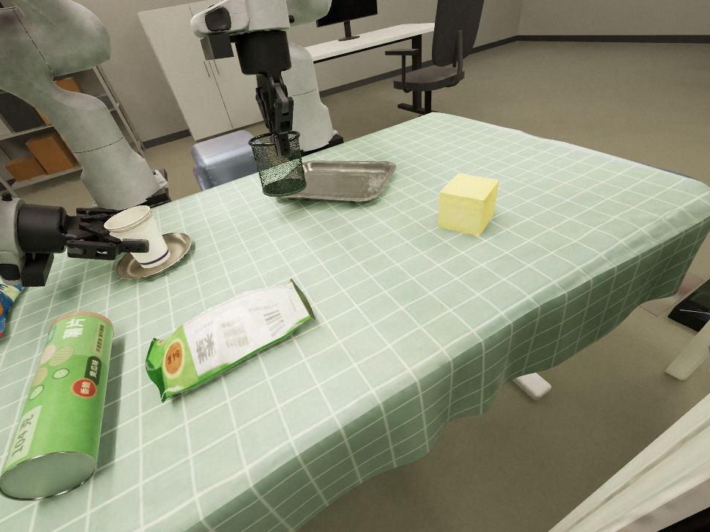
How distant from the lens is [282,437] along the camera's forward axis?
0.325m

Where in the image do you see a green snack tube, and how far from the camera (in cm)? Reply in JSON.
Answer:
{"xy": [49, 431], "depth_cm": 28.9}

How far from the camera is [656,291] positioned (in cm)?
57.8

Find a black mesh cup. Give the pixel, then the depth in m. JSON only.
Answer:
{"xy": [282, 190], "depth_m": 0.609}

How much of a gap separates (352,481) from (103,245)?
1.607ft

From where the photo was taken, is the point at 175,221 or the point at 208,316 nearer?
the point at 208,316

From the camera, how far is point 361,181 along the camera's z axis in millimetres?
737

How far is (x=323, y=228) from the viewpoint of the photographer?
23.98 inches

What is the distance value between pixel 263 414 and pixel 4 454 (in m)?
0.294

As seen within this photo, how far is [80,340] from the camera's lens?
1.245ft

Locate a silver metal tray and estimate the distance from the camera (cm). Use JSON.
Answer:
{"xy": [333, 175], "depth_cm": 77.9}

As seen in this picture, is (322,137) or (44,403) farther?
(322,137)

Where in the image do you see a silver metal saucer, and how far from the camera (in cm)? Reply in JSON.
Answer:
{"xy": [177, 240], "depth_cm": 64.0}

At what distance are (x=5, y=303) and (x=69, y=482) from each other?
0.416m

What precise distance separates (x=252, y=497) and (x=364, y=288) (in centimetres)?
27.6

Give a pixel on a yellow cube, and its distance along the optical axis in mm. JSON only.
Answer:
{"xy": [471, 196], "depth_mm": 498}

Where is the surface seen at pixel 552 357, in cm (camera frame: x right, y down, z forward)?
(29.9, 13.9, 50.0)

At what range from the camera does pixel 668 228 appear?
0.505 meters

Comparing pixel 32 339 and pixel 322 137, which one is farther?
pixel 322 137

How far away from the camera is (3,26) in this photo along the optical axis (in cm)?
55.1

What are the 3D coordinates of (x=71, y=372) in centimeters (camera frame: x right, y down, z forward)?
(-30.8, 11.5, 34.3)

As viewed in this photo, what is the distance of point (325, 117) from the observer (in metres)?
0.912
